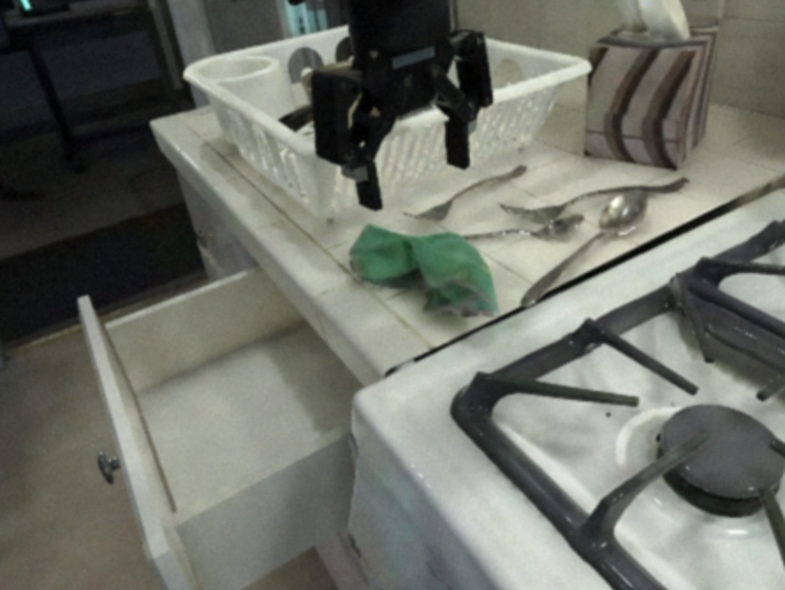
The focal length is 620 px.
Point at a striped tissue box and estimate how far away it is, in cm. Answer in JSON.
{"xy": [630, 80], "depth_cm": 65.6}
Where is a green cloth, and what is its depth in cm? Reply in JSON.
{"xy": [388, 256], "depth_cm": 52.4}
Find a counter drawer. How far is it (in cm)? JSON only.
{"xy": [238, 520], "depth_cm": 47.8}
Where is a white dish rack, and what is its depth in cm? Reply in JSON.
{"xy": [243, 104], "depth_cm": 65.4}
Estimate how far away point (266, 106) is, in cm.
81.0
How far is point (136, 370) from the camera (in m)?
0.70
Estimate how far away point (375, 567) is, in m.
0.43
